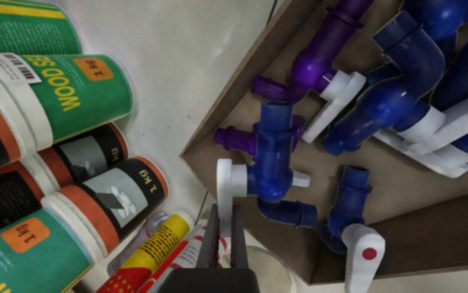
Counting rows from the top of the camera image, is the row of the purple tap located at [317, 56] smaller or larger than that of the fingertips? smaller
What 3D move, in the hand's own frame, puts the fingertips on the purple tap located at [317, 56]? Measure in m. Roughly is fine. right: 0.06 / up: 0.12 / forward: 0.01
